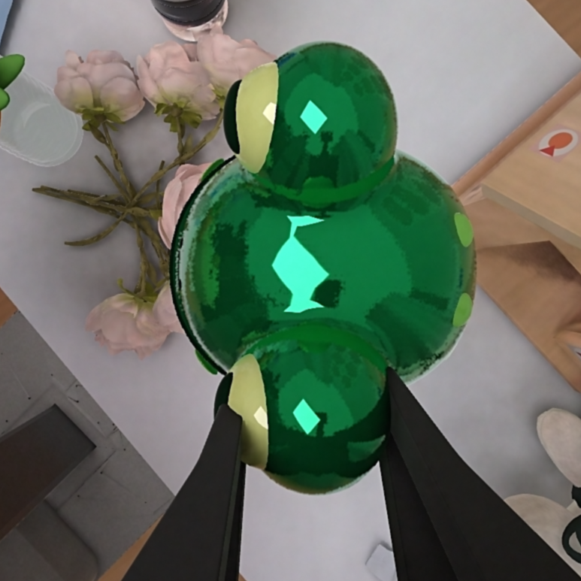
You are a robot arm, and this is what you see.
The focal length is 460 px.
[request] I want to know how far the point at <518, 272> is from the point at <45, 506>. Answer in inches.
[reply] about 37.6 inches
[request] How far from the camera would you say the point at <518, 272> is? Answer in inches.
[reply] about 18.0 inches
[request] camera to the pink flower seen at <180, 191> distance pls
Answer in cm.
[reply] about 38.4 centimetres
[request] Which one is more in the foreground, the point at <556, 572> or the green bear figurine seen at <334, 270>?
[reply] the point at <556, 572>
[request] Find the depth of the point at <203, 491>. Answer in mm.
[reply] about 87 millimetres
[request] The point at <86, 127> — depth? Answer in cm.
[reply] about 43.0 centimetres
